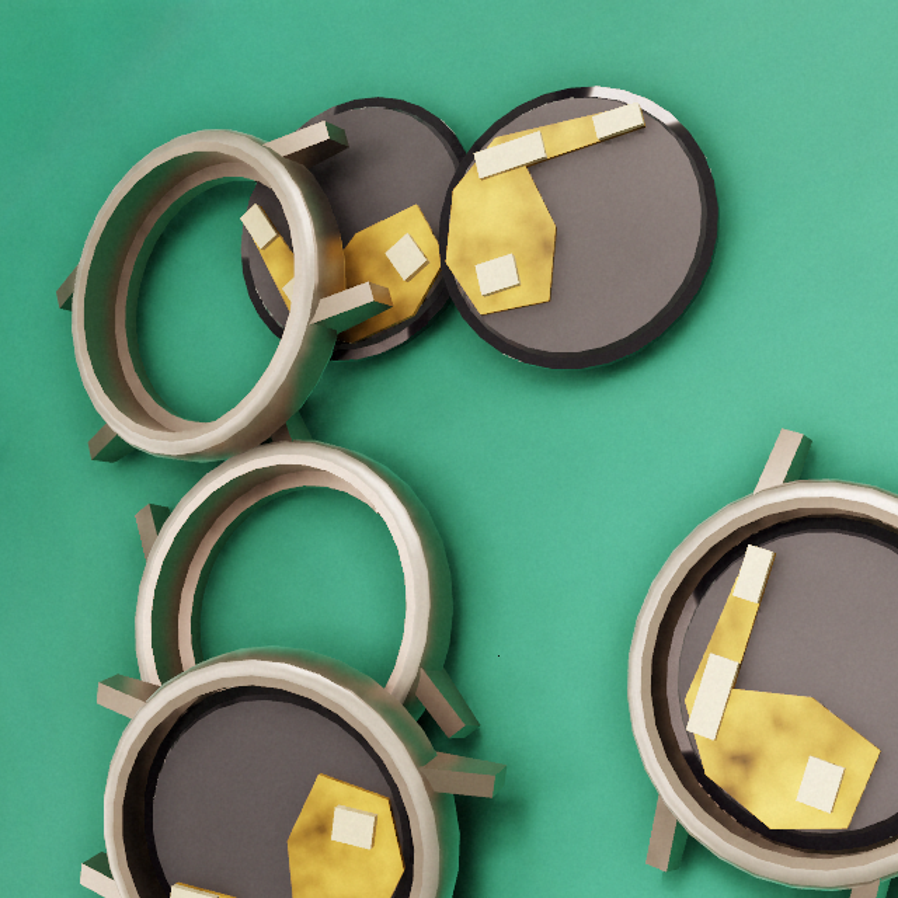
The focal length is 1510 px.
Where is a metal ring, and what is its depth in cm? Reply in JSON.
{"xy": [133, 406], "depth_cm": 20.7}
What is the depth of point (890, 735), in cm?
16.3
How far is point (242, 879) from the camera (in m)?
0.18
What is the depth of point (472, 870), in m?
0.18
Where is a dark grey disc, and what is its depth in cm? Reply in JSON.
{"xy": [543, 265], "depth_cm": 18.7}
